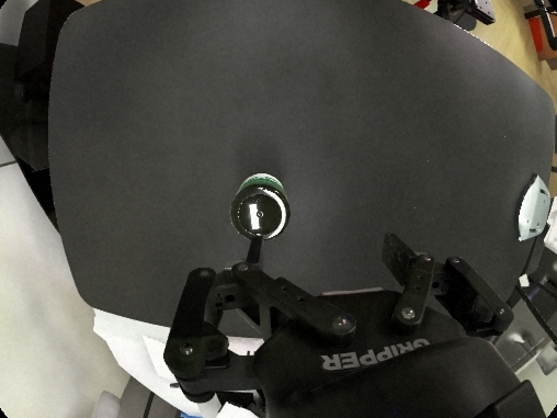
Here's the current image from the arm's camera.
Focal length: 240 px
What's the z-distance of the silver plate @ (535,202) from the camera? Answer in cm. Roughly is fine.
36 cm

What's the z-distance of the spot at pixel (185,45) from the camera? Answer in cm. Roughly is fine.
28 cm

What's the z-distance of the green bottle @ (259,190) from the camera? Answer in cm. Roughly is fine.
23 cm

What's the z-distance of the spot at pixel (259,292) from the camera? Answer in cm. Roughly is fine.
9 cm

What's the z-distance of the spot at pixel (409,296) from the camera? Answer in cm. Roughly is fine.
8 cm

